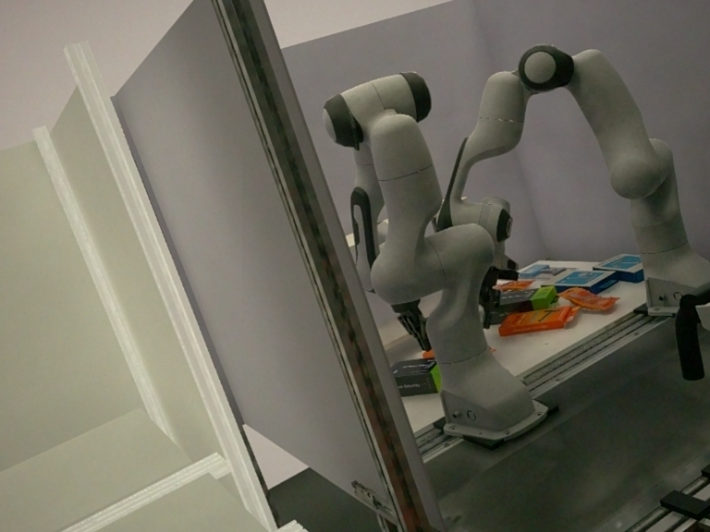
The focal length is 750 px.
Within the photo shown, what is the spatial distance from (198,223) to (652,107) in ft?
4.103

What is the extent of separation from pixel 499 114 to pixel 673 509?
99.9 cm

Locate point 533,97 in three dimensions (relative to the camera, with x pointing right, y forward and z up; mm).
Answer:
(576, 2401, 543)

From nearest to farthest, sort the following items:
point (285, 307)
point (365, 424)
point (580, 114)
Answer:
point (365, 424) → point (285, 307) → point (580, 114)

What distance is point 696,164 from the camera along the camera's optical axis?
1972mm

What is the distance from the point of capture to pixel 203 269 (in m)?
1.874

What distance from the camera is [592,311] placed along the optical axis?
192.8 centimetres

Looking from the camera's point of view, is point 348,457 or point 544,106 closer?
point 348,457

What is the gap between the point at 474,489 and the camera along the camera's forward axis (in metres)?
1.277

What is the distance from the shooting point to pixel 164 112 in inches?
64.60

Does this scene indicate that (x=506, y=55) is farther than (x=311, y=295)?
Yes

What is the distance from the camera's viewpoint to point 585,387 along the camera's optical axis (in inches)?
59.57

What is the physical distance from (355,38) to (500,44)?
50.0cm

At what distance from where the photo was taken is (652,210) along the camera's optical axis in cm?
172.1

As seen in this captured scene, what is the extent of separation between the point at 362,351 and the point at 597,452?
18.17 inches

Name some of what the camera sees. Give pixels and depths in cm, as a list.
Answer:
- orange razor box (555, 318): 189.7 cm
- orange razor bag (585, 301): 195.4 cm

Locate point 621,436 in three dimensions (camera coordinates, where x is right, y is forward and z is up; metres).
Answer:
(0.459, 1.283, -0.293)

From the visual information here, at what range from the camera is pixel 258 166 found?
1267 mm
